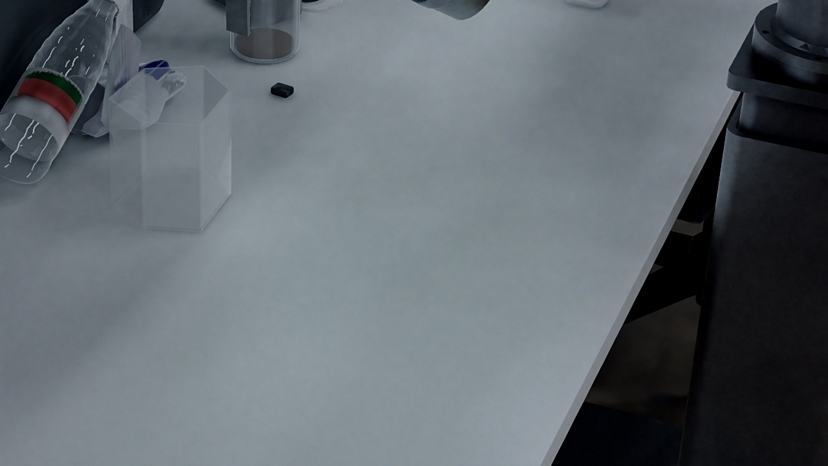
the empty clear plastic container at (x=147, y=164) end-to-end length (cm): 15
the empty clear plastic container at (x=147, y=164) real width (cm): 11
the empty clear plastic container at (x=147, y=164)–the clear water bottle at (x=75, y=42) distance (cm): 18
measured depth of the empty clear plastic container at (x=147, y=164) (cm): 177
